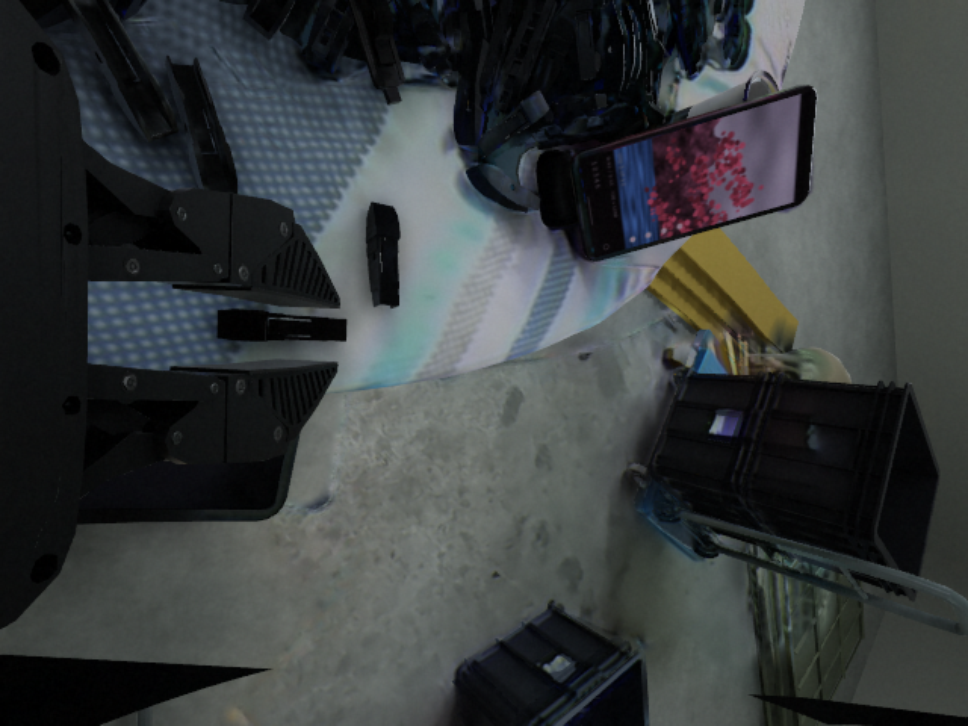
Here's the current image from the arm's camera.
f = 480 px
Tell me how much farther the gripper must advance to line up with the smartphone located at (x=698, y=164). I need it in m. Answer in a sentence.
The forward offset of the smartphone located at (x=698, y=164) from the gripper's fingertips along the gripper's axis is 0.131m.
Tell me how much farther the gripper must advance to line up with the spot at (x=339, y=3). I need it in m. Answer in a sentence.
The forward offset of the spot at (x=339, y=3) from the gripper's fingertips along the gripper's axis is 0.020m.
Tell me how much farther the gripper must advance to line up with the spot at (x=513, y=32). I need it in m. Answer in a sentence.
The forward offset of the spot at (x=513, y=32) from the gripper's fingertips along the gripper's axis is 0.099m.
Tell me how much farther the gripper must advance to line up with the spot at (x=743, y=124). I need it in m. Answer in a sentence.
The forward offset of the spot at (x=743, y=124) from the gripper's fingertips along the gripper's axis is 0.123m.
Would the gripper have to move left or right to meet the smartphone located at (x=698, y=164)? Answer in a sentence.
Horizontally, the smartphone located at (x=698, y=164) is offset from the gripper to the right.
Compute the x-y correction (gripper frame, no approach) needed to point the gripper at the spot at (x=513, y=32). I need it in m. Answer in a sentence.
Aligning the claw with the spot at (x=513, y=32) in the gripper's own frame takes 0.085m to the right and 0.183m up.
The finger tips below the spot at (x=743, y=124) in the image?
Yes.
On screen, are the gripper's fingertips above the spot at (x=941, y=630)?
Yes.
